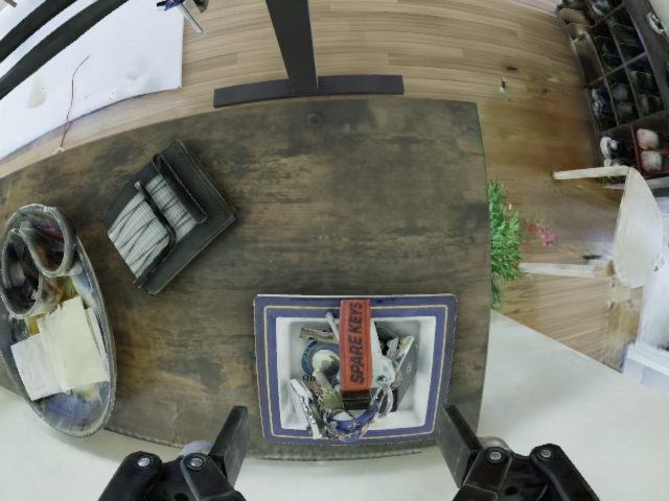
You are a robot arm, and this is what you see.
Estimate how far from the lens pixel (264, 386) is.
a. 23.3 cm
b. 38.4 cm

a.

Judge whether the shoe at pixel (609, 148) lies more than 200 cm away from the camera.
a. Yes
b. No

b.

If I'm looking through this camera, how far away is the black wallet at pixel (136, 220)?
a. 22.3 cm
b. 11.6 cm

a.

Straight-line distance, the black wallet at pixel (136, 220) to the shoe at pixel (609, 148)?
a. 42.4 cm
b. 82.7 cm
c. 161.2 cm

c.

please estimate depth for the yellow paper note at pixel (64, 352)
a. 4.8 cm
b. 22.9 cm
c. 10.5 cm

b.

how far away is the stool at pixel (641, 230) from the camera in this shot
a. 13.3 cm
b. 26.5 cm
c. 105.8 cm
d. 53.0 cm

d.

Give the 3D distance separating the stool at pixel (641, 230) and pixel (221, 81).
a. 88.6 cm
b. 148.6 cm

b.

